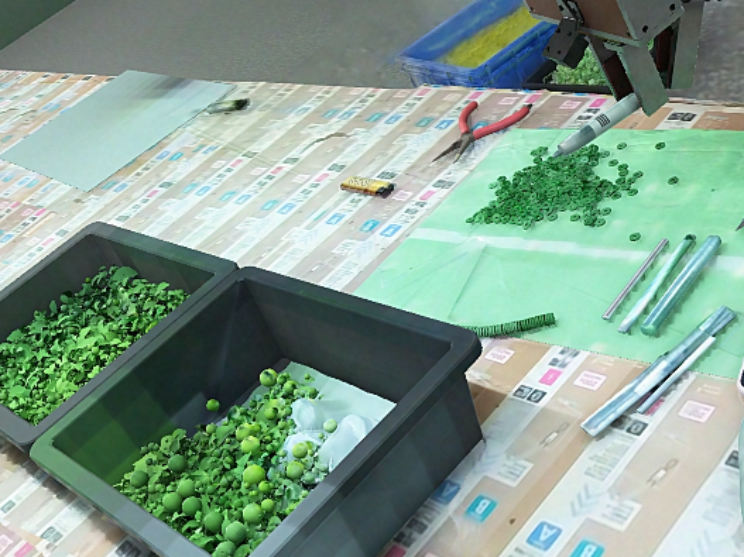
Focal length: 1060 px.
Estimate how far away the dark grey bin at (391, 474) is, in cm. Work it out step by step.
True size: about 25.2 cm
Opposite edges: (156, 554), (382, 303)
Size in the image = sqrt((382 - 156)^2 + (554 - 303)^2) = 338 px
Distance = focal length * true size / size in the image = 1060 * 25.2 / 338 = 79.0 cm
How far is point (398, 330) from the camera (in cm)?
80.4
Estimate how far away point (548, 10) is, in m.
0.85
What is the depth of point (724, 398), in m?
0.75
